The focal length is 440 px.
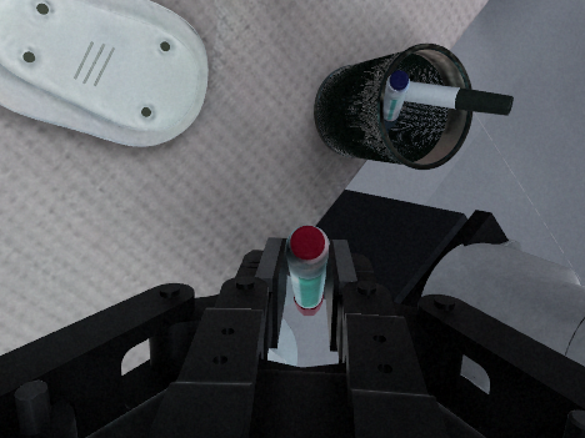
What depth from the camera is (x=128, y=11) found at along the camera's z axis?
0.290m

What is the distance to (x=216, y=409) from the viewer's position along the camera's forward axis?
6.1 cm

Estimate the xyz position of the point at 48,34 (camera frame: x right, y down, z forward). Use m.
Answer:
(-0.149, -0.113, 0.263)

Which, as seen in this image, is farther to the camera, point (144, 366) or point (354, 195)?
point (354, 195)

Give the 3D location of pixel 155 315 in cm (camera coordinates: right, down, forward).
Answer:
(-3.1, 2.2, 10.0)

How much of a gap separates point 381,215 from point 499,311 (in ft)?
0.717

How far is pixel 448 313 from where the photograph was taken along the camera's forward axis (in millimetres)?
103

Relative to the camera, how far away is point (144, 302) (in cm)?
10.5

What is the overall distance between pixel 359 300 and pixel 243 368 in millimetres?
43

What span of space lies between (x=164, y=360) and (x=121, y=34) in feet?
0.804

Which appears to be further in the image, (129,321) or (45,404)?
(129,321)

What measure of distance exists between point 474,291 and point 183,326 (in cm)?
37.8

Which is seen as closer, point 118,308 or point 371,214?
point 118,308

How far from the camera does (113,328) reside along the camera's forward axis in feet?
0.308

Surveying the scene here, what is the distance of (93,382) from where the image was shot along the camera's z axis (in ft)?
0.290

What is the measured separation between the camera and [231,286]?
0.375ft

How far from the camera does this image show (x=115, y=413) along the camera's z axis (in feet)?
0.311
